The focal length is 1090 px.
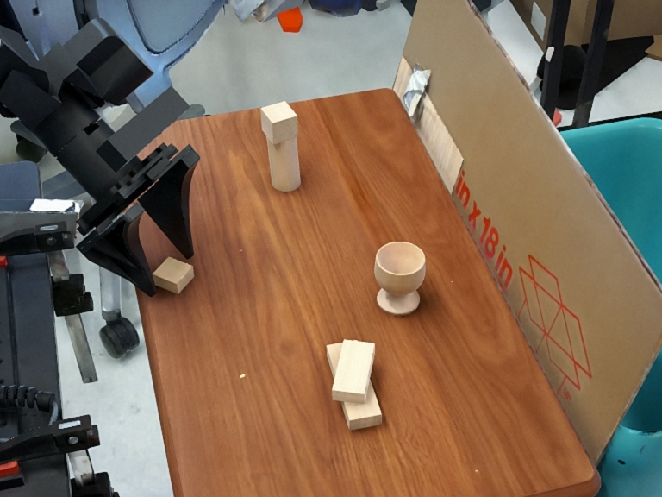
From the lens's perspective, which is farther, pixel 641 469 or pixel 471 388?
pixel 471 388

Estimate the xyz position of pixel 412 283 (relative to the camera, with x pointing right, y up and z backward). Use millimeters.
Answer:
(76, -32, -1009)

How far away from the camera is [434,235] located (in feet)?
3.687

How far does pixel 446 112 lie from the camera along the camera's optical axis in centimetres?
121.6

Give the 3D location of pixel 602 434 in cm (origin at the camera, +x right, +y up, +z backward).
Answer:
(23.1, -15.8, -92.2)

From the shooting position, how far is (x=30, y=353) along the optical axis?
105.3cm

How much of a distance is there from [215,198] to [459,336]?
319mm

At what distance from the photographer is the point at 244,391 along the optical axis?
3.198 ft

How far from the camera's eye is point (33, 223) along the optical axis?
1.177m

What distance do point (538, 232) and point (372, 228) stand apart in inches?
7.39

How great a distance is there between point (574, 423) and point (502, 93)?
1.107 ft

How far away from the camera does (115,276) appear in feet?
6.545

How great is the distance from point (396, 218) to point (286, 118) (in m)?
0.155

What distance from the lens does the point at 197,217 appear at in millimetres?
1148

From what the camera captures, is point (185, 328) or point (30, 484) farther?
point (185, 328)

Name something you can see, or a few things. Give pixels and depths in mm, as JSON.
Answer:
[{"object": "wooden goblet cup", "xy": [397, 277], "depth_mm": 1001}, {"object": "wooden rectangular block", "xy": [352, 380], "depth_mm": 944}]

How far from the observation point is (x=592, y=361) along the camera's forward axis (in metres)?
0.936

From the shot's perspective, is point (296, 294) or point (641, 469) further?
point (296, 294)
